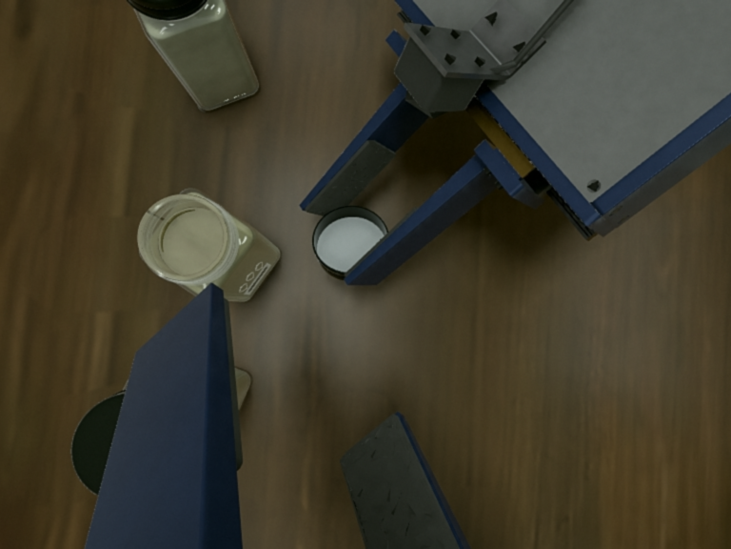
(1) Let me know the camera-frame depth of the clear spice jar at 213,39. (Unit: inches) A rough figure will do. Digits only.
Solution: 9
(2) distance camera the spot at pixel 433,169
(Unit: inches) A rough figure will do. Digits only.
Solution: 12
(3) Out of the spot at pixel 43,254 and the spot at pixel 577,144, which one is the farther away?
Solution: spot at pixel 43,254
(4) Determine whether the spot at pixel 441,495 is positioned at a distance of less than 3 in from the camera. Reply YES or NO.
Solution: NO
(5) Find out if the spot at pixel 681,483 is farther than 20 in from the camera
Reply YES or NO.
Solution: NO
